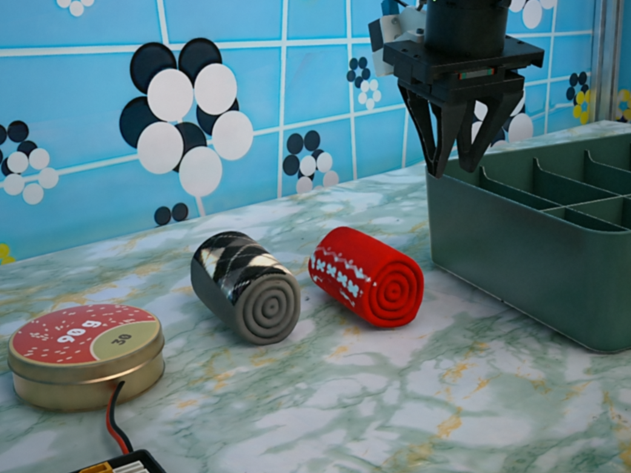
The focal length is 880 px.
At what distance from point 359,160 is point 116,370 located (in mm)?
627

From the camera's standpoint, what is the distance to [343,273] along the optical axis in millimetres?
650

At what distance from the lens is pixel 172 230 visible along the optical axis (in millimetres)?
878

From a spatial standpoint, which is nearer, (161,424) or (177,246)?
(161,424)

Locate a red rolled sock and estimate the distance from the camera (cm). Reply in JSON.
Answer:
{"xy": [373, 297], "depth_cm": 62.7}

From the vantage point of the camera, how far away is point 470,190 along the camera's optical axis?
2.228ft

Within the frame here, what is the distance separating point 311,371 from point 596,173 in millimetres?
377

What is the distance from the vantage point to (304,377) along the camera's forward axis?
0.57m

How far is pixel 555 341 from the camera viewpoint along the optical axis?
617 millimetres

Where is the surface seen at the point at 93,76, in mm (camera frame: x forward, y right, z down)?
(864, -220, -159)

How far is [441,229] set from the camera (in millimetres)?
736

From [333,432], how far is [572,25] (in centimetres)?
99.2

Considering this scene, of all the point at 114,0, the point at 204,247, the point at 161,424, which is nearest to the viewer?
the point at 161,424

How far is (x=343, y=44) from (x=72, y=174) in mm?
375

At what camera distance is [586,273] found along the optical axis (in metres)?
0.58

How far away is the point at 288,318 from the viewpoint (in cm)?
62.0

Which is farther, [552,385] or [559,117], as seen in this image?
[559,117]

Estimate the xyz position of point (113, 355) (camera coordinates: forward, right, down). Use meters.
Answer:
(0.536, -0.124, 0.073)
